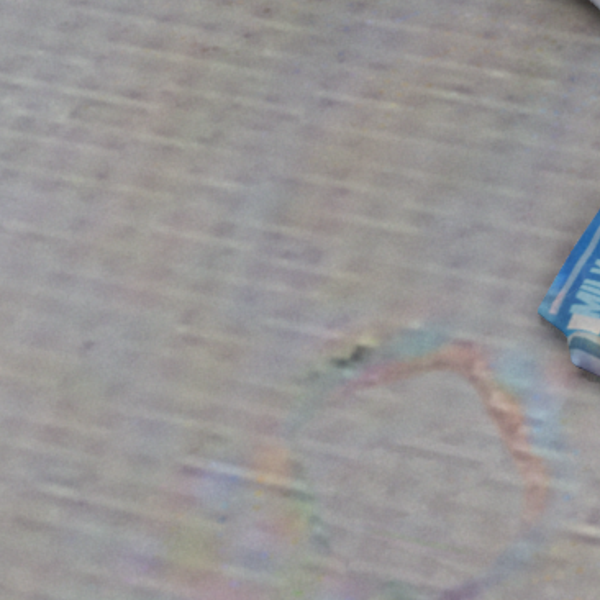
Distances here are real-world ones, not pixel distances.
**Question:** Work out how far the point at column 231, row 540 is from the point at column 271, row 553. Answer in a sentence.
**Answer:** From the point at column 231, row 540 to the point at column 271, row 553 it is 10 millimetres.

**Question:** So how far away from us is the point at column 143, row 400 in this picture? Answer in a sentence.
**Answer:** The point at column 143, row 400 is at a depth of 701 millimetres.

**Question:** What depth does the camera see the point at column 461, row 505 at? Answer in a sentence.
**Answer:** Seen from the camera, the point at column 461, row 505 lies at a depth of 678 millimetres.

**Question:** 300 millimetres — is the point at column 158, row 58 closer than that to the camera? Return a boolean.
**Answer:** false

**Question:** Check whether the distance from the camera to the point at column 386, row 443 is below 900 millimetres. Return a boolean.
**Answer:** true

